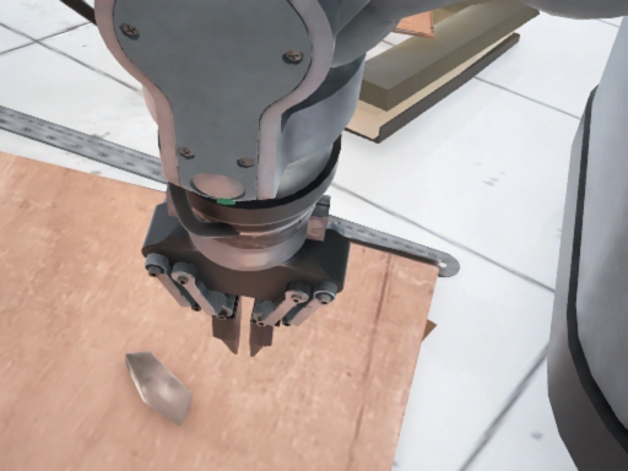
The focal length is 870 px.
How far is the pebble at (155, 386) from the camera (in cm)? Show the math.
True size ≈ 2.3 cm
Endpoints: (142, 399), (170, 373)
Size in pixels = √((170 − 142)² + (399 − 373)²) = 38 px
Depth = focal length × true size / size in pixels = 870 × 2.3 / 38 = 52.7 cm
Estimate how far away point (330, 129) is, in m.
0.281
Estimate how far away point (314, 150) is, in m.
0.283
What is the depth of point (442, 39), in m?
0.896
